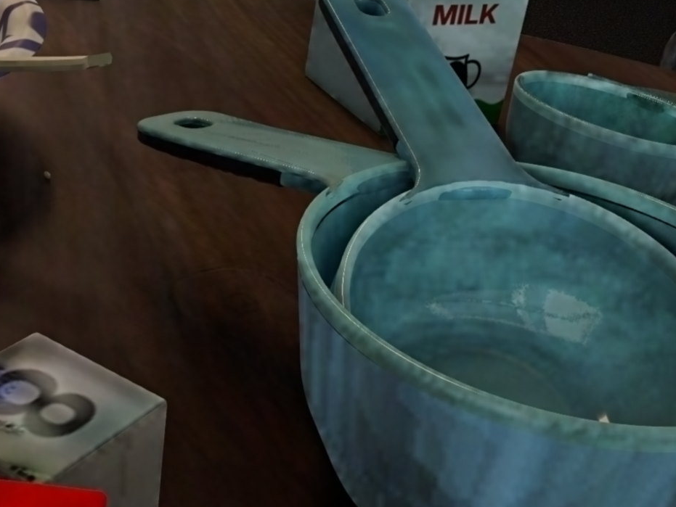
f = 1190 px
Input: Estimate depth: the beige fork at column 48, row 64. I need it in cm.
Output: 25.3
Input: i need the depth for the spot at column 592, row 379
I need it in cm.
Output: 24.4
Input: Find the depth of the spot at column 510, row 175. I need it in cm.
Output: 23.8
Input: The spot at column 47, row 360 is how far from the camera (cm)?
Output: 20.0
